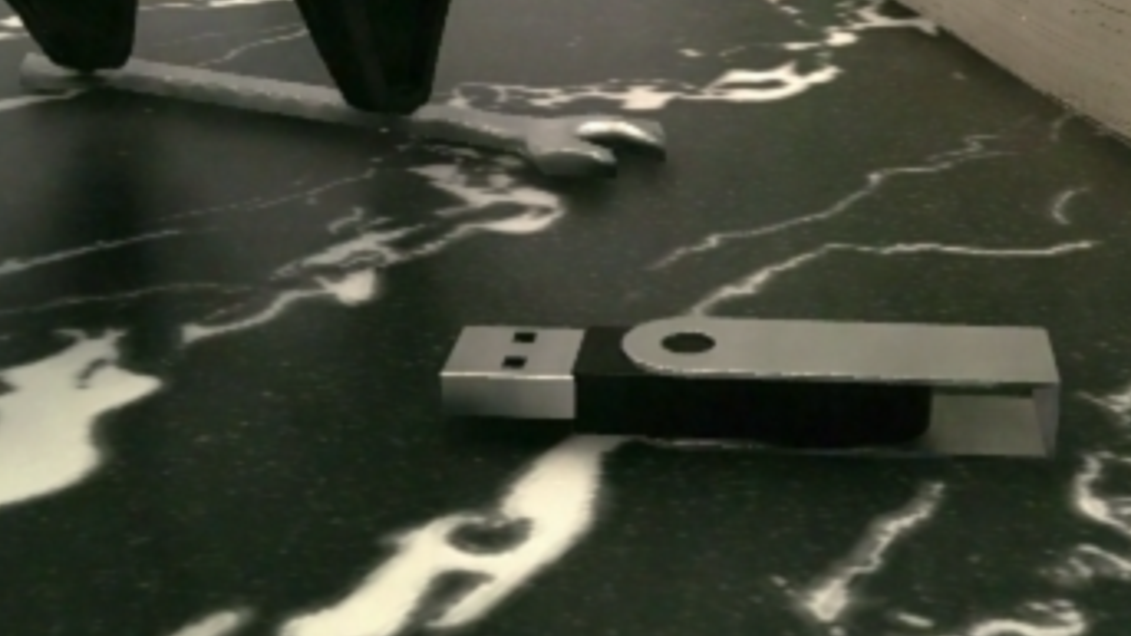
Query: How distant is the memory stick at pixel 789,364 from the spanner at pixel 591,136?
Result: 94 mm
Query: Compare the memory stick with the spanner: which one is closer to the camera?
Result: the memory stick
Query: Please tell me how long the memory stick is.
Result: 58 mm
